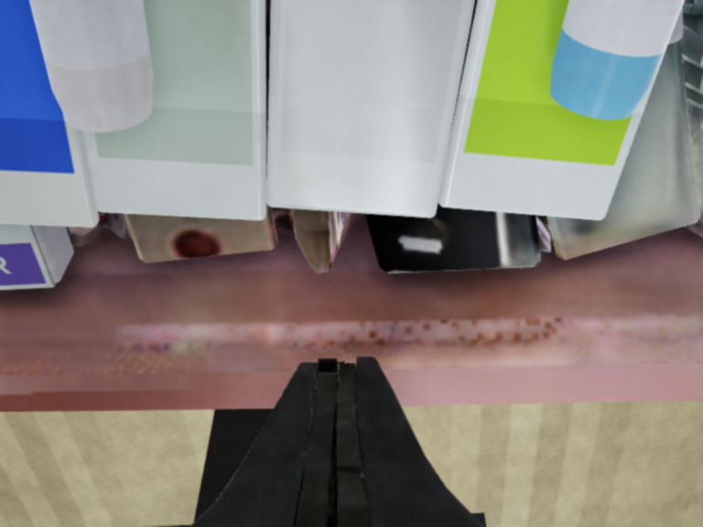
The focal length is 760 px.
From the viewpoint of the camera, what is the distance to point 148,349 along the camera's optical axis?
12.6 cm

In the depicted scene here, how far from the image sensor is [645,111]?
11.7 centimetres

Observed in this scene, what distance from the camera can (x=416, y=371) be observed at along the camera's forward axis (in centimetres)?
12.6

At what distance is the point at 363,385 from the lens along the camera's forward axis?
95 mm

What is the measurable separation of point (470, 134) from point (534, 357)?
0.135 ft

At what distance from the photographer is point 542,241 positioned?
0.13 metres

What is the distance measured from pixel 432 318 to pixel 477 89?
4.2 centimetres

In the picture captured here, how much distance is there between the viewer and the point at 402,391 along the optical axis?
129 mm

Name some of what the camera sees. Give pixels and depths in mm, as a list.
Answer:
- white marker [99, 68]: 88 mm

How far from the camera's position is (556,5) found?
3.78 inches

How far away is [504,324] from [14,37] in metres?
0.09

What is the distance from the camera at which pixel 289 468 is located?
7.5 cm

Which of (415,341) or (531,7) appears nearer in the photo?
(531,7)

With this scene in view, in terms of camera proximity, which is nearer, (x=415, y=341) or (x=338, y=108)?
(x=338, y=108)

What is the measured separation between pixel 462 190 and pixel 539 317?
1.17 inches

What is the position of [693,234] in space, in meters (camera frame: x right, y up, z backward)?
(0.064, 0.005, -0.141)

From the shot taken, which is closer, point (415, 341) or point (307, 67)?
point (307, 67)

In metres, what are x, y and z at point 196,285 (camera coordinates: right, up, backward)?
(-0.028, -0.004, -0.134)
